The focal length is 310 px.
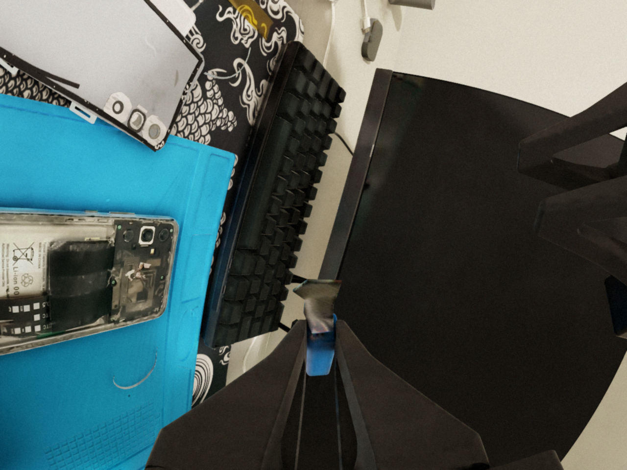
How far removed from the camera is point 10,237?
0.317 ft

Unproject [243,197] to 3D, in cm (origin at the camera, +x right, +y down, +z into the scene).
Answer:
(-5.9, -3.1, 25.5)

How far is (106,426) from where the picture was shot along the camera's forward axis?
179 mm

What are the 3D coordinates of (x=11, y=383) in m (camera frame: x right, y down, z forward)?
(-0.177, 0.087, 0.105)

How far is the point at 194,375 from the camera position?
0.278 m

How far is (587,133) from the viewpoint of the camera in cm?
8.1

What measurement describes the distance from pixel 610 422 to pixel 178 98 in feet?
3.465

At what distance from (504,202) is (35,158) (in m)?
0.323

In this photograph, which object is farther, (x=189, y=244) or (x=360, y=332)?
(x=360, y=332)

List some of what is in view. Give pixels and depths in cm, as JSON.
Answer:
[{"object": "black keyboard", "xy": [266, 183], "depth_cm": 25.6}, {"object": "yellow tape strip", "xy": [247, 11], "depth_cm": 20.0}, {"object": "dark grey rounded bar", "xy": [376, 36], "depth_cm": 43.5}, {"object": "white box", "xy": [180, 15], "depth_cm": 14.4}]

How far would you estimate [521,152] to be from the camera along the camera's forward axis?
99mm

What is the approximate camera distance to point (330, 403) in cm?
29.5

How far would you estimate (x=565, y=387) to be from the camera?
20.0 cm

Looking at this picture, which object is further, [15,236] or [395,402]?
[15,236]

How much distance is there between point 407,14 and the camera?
1.931 ft

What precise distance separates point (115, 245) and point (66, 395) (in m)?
0.116

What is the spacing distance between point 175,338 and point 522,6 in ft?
2.972

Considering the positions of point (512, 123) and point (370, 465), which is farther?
point (512, 123)
